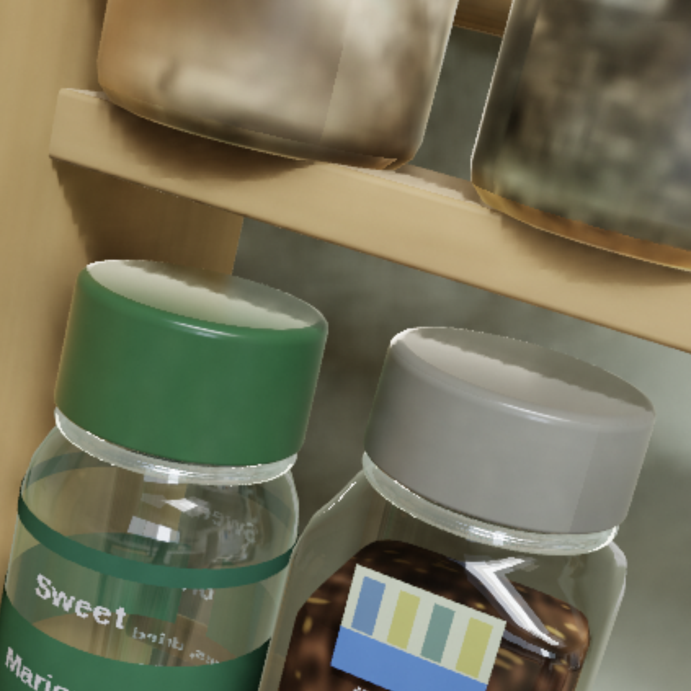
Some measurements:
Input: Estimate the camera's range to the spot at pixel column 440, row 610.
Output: 13.7 centimeters.
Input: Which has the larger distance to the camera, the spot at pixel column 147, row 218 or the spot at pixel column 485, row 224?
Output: The spot at pixel column 147, row 218.
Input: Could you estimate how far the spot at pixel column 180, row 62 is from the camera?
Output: 13.9 centimeters.
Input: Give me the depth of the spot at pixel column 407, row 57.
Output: 14.5 centimeters.
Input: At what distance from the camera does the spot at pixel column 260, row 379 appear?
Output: 15.4 centimeters.
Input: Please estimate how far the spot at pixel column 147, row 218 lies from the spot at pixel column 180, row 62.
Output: 5.3 centimeters.
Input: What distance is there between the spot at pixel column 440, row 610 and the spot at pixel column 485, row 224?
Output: 4.6 centimeters.
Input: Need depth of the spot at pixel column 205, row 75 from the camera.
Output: 13.9 centimeters.
